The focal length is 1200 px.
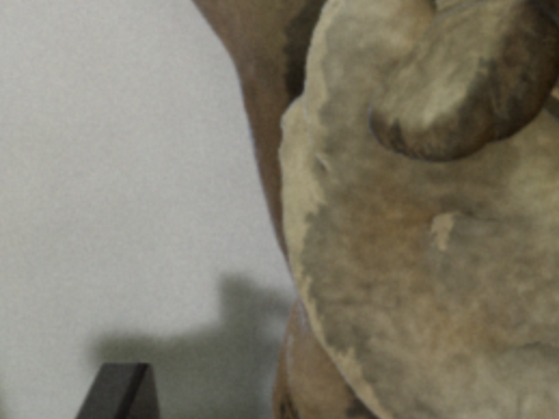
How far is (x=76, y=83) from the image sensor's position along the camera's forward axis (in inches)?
8.93

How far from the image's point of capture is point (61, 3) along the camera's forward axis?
0.221m

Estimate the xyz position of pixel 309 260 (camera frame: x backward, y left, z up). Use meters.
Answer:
(-0.148, -0.004, -0.006)

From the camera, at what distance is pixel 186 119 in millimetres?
227

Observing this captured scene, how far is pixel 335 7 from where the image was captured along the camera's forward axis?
14.1 cm

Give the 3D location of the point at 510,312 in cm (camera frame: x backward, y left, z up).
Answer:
(-14.5, -2.8, -1.3)

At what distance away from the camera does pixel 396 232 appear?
0.145 meters

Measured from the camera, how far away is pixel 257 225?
23.4 cm

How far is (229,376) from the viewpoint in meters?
0.248

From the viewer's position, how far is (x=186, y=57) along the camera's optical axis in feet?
0.730

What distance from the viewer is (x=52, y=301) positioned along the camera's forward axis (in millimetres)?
245
